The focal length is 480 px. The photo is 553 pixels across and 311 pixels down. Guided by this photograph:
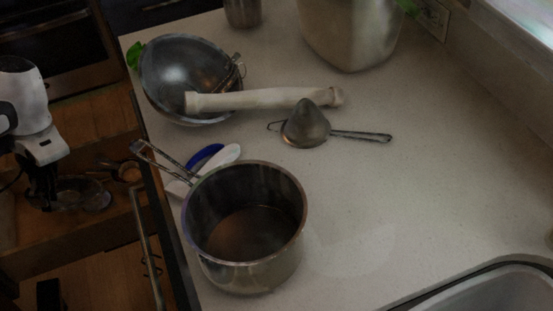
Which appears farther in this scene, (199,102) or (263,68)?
(263,68)

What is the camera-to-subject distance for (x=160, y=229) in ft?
2.66

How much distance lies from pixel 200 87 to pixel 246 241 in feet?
1.21

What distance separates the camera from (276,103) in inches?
34.21

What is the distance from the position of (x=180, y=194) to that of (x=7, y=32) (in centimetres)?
169.5

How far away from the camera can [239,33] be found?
3.640ft

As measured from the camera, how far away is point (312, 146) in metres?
0.85

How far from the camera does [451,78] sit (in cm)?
95.0

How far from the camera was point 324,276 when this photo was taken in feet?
2.26

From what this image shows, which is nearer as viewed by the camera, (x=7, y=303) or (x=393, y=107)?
(x=393, y=107)

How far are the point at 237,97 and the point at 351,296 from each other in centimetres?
39.1

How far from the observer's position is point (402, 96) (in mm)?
926

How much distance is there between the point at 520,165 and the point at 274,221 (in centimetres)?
41.5

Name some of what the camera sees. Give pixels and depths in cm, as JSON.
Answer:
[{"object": "steel saucepan", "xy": [242, 240], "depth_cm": 73.1}, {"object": "rolling pin", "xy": [251, 98], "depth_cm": 85.9}]

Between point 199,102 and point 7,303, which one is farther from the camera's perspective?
point 7,303

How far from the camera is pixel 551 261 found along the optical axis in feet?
2.24

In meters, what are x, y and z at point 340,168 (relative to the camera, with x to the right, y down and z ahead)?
(0.109, 0.021, 0.819)

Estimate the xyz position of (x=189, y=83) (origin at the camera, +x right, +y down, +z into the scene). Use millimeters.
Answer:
(-172, -142, 960)
